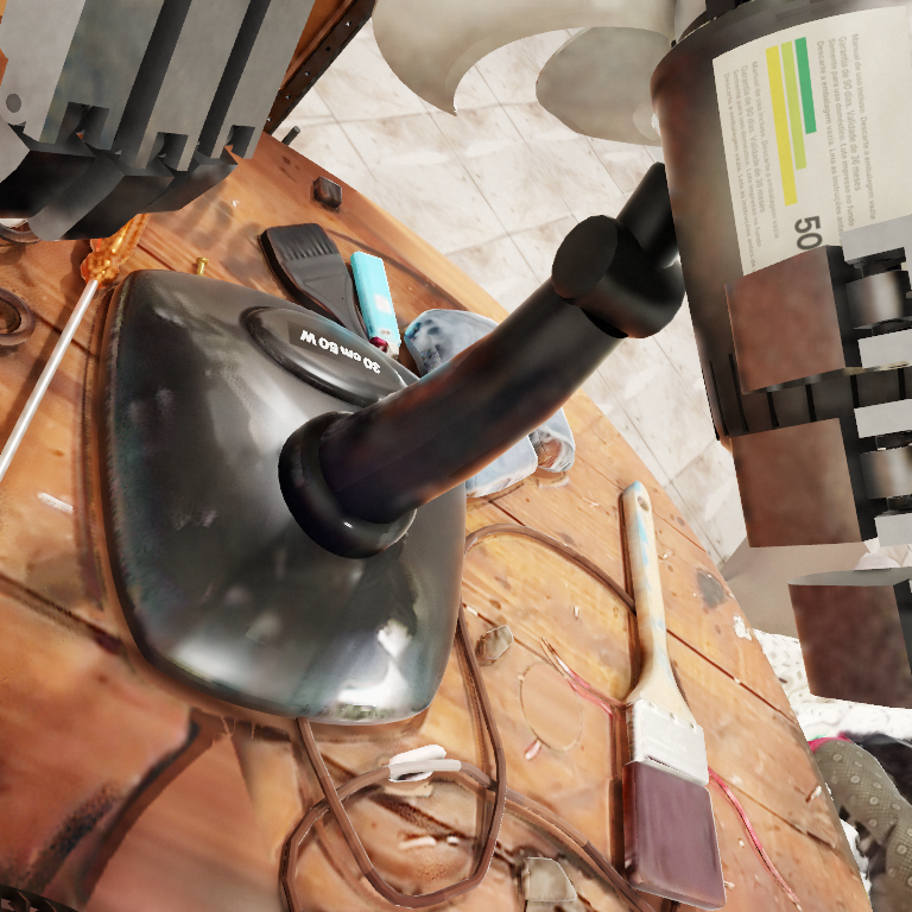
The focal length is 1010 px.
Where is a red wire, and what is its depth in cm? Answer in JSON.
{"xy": [767, 860], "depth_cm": 65.9}
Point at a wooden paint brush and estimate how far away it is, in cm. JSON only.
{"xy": [690, 857], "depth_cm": 58.2}
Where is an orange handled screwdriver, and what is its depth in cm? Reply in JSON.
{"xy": [103, 257], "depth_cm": 49.6}
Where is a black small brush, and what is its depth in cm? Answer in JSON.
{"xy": [321, 270], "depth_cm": 62.1}
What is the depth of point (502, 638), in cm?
58.1
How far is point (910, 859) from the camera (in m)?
1.151
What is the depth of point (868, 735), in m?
1.322
